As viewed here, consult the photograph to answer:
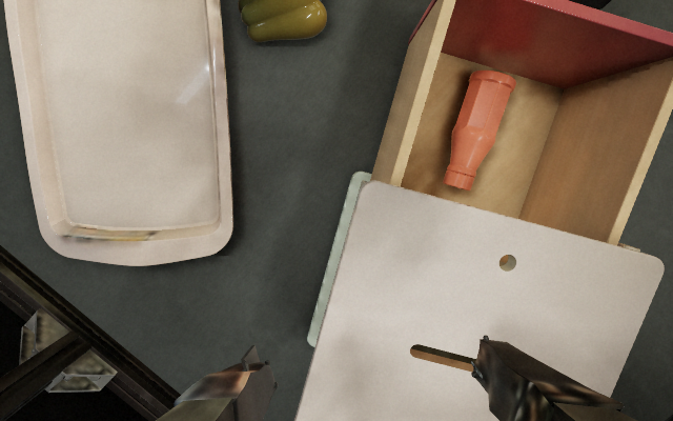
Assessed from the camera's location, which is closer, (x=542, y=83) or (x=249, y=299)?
(x=542, y=83)

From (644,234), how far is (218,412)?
0.33 metres

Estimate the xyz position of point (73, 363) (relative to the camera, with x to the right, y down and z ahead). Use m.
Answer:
(-0.190, 0.111, 0.251)

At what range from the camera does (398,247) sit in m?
0.16

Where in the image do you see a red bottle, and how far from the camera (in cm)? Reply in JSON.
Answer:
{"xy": [491, 106], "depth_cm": 21.9}

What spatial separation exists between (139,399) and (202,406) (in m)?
0.26

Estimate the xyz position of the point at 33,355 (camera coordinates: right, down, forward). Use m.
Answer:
(-0.210, 0.100, 0.241)

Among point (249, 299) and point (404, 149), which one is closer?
point (404, 149)

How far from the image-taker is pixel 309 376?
173 mm

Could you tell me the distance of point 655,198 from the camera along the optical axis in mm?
269

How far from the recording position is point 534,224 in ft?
0.53

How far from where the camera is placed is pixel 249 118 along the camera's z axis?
10.26 inches

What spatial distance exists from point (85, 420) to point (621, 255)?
1.161ft

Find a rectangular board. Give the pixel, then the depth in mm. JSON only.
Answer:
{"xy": [153, 183], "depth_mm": 266}

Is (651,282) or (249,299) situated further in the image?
(249,299)

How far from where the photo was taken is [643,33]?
0.512 feet

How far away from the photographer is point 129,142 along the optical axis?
0.26 m

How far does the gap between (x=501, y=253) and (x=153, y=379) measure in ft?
0.94

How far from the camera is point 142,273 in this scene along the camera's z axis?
0.917 feet
